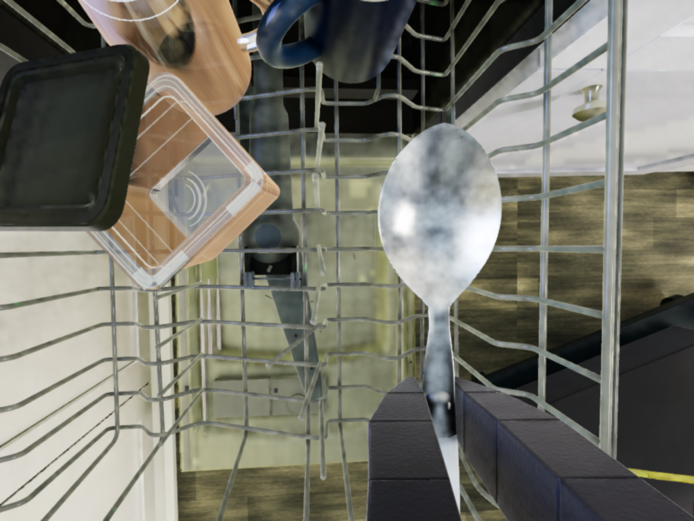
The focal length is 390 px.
Along the optical axis, what's the offset from the spoon at (447, 213) to the black rectangular slab at (44, 170)? Answer in inches.
=> Roughly 2.7 inches
How long would a straight line from the spoon at (447, 213) to the black rectangular slab at (44, 170) be? Answer in inches.
=> Roughly 8.3 inches
Compute the depth difference, the surface at (608, 190) minus the surface at (615, 462). Answer in inches.
=> Roughly 3.7 inches
Tell me the distance from the camera to the surface at (667, 431). Answer in inches.
=> Roughly 31.3 inches
